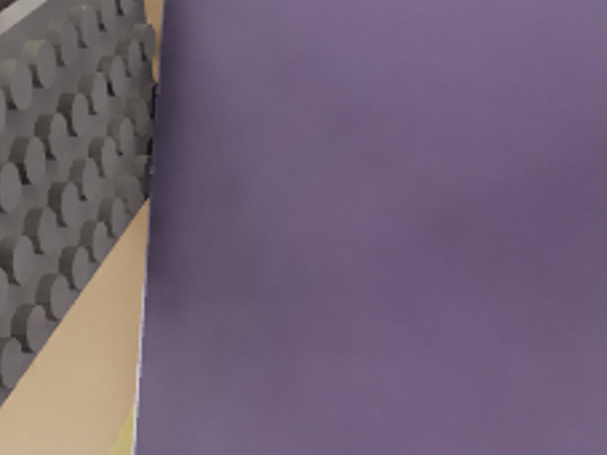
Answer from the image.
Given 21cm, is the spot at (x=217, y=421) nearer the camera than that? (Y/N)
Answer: Y.
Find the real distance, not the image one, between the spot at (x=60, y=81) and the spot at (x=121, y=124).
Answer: 1cm.
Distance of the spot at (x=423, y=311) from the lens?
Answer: 9cm.
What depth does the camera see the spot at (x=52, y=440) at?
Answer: 15cm.
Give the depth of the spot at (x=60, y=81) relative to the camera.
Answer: 8cm.
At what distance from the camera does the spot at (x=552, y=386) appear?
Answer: 9cm.
